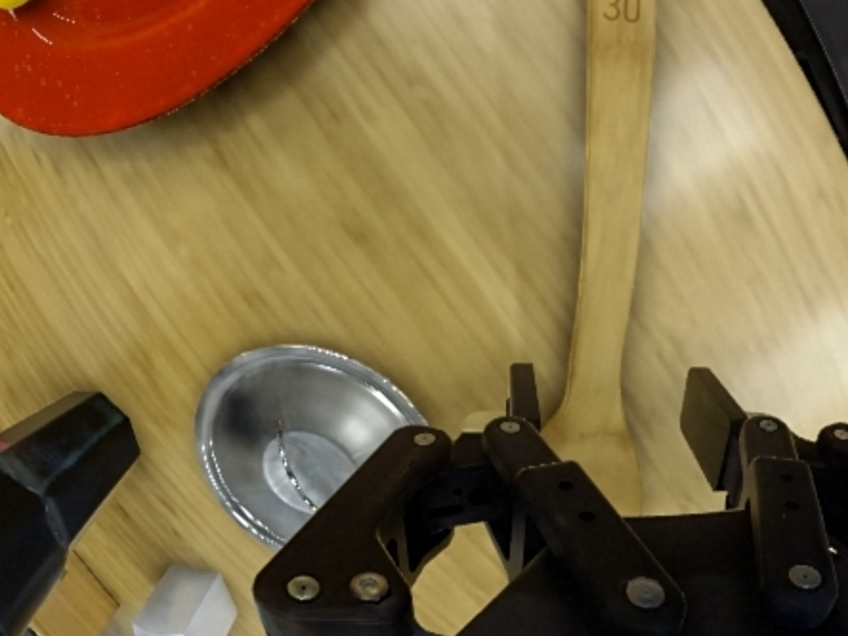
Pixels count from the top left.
Compared with the jaws, the salt shaker is off to the left.
Compared with the jaws, the spot at (58, 2) is off to the left.
Compared with the jaws, the spot at (199, 296) is off to the left.
Compared with the jaws, the spot at (524, 300) is off to the left.
From the fingertips, the distance to the wooden slotted spatula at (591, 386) comes to 0.044 metres.
In the pointing direction, the distance still to close between the jaws and the salt shaker is 0.005 metres.
The fingertips would draw level with the spot at (524, 300) after a forward move of 0.052 metres.
